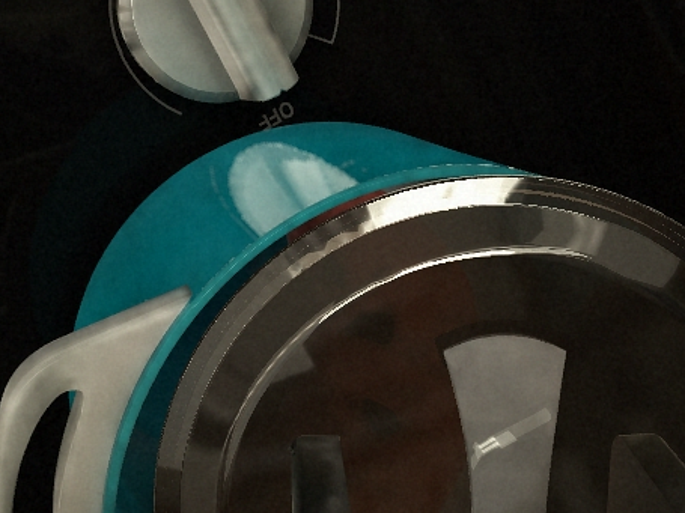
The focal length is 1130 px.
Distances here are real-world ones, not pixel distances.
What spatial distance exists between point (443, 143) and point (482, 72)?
0.019 m

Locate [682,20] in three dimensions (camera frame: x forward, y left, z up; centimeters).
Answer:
(27.8, -8.3, 5.8)

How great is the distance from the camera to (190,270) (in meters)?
0.179

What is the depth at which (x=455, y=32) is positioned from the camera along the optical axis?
25.9 centimetres

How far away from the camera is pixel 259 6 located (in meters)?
0.222

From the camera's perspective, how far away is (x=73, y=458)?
16.8 cm

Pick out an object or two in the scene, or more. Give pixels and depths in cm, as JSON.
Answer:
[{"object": "stove knob", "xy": [179, 32], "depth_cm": 23.1}]

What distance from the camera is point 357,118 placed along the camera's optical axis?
25.6 cm

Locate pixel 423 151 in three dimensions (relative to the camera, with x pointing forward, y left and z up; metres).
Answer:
(0.195, -0.014, 0.018)

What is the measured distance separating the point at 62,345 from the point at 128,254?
0.049m

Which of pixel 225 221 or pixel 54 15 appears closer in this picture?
pixel 225 221

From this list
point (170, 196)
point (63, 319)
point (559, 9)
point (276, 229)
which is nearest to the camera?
point (276, 229)

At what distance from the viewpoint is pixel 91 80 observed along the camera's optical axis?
0.769 ft

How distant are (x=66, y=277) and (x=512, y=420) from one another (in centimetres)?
11.2

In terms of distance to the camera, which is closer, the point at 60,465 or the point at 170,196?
the point at 60,465

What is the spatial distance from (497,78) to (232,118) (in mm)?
64

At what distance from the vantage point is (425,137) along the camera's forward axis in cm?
26.3

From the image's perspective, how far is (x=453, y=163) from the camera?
0.180 m
